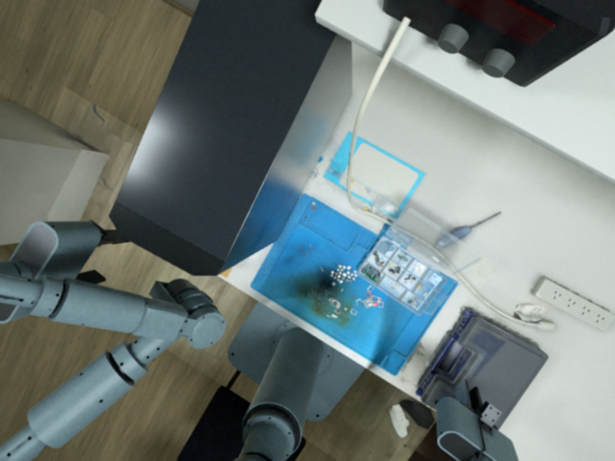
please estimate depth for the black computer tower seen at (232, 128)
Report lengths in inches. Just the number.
19.2
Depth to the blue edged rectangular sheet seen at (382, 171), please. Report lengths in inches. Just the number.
34.1
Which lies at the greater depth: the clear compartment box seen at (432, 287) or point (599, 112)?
clear compartment box seen at (432, 287)
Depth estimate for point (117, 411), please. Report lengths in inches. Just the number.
77.5
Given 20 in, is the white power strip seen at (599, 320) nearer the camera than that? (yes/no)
No.
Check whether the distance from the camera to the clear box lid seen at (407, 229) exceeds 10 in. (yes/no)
Yes.
